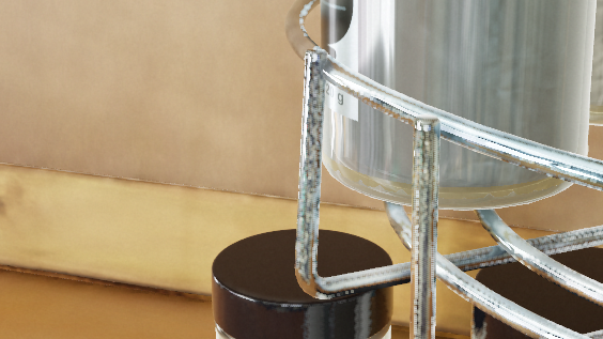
1. Compared to the spot at (361, 82), how much farther from the lens is the spot at (22, 17)? [inches] Number only.
13.4
2. Can you tell how far the spot at (214, 255) is from the camera? [inches] Number only.
19.0
3. The spot at (563, 209) and the spot at (259, 275): which is further from the camera?
spot at (563, 209)
4. Tell me the distance between the camera and the spot at (52, 256). [inches] Number only.
20.0
5. I need the actual distance from the spot at (52, 256) to the spot at (111, 93), not the on-screen one. [inches] Number only.
2.9
6. Does the spot at (111, 93) lie beyond 10 in of the camera? (yes/no)
yes
